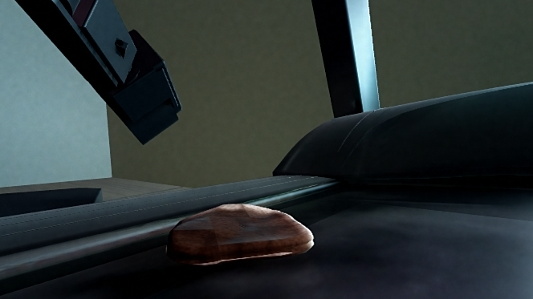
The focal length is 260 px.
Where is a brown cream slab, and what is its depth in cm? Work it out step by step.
Pixel: (243, 234)
Edges: (167, 240), (303, 225)
Span in pixels = √((303 − 167)² + (240 − 225)²) = 137 px
Physical span ≈ 8.8 cm
Depth = focal length × physical span / span in pixels = 260 × 8.8 / 137 = 16.7 cm
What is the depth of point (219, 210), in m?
0.220
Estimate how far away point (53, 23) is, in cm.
26.5
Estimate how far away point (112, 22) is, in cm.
31.4
